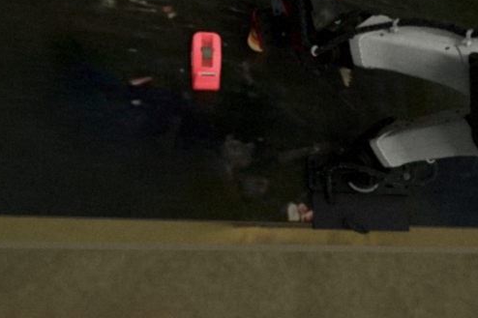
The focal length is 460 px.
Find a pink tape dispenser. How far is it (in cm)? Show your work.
Position in the image: (201, 77)
Edge pixels: (206, 33), (206, 89)
Apparent span = 89 - 33 = 56 px
Real span ≈ 10.6 cm
Depth = focal length × real span / apparent span = 460 × 10.6 / 56 = 87.1 cm
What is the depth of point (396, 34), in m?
0.575
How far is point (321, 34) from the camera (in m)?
0.647
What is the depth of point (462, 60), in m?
0.500
